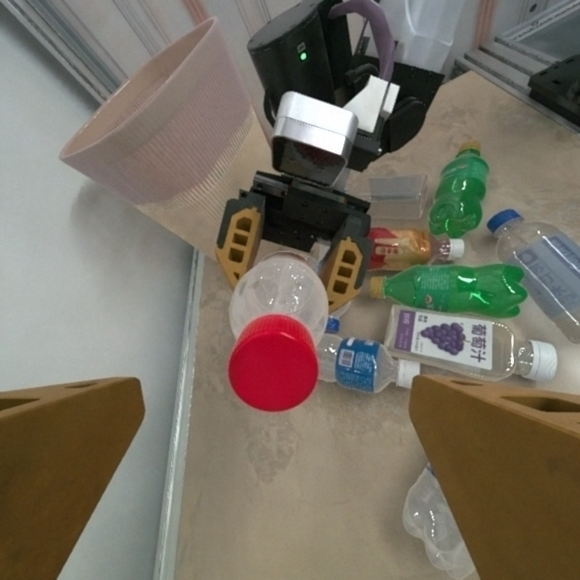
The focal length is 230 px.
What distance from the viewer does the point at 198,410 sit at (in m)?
0.400

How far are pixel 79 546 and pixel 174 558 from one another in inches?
4.88

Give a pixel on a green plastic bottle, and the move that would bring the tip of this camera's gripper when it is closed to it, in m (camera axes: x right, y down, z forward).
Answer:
(451, 204), offset (0.220, -0.146, 0.237)

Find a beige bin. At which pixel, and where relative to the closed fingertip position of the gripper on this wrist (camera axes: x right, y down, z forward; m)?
(205, 224), offset (-0.131, -0.137, 0.298)

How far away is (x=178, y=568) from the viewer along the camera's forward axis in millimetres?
306

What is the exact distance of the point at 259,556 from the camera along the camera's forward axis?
276 mm

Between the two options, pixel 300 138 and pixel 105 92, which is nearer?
pixel 300 138

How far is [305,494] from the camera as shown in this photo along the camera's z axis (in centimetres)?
28.4

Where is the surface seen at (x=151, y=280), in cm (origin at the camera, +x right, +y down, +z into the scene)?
(-31.4, -2.2, 52.3)

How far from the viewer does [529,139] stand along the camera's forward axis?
1.208 feet

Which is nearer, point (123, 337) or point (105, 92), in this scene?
point (123, 337)

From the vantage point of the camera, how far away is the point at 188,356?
48.6 cm

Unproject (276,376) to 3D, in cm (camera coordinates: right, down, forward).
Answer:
(-0.4, 2.9, 7.7)

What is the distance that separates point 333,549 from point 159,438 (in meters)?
0.347

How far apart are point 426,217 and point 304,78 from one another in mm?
305

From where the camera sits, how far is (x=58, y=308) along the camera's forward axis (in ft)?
1.167

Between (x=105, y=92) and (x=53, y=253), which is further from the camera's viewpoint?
(x=105, y=92)

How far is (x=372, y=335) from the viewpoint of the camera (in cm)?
33.5

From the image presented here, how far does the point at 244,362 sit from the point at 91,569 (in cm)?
48.7

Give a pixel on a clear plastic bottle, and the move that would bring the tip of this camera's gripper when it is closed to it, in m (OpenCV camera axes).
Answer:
[277,285], offset (-0.001, -0.033, 0.040)
